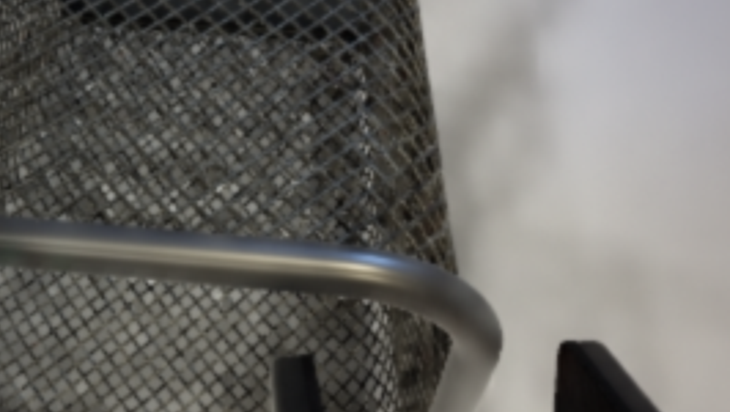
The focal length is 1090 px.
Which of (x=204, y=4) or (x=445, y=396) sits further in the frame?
(x=204, y=4)

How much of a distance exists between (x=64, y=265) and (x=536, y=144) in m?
0.140

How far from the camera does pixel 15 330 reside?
0.212 metres

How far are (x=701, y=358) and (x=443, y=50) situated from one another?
0.275 feet

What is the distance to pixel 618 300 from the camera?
0.741 feet

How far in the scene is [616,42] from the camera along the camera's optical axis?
25.0cm

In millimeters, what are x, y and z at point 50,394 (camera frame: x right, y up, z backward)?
(-62, -37, -210)

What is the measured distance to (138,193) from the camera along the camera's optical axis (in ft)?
0.749

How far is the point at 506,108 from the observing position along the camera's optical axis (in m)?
0.242

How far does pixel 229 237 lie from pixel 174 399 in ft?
0.330

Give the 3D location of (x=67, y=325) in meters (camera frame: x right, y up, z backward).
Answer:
(-0.060, -0.024, -0.214)

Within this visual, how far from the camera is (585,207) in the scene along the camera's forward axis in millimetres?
234

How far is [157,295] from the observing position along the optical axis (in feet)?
0.721

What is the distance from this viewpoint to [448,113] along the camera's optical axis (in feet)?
0.788

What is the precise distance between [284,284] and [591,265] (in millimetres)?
122

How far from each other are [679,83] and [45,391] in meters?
0.149

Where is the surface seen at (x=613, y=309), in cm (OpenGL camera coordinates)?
(4.9, -2.1, -22.5)

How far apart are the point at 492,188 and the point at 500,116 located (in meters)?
0.017

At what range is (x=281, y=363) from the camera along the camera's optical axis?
158 millimetres
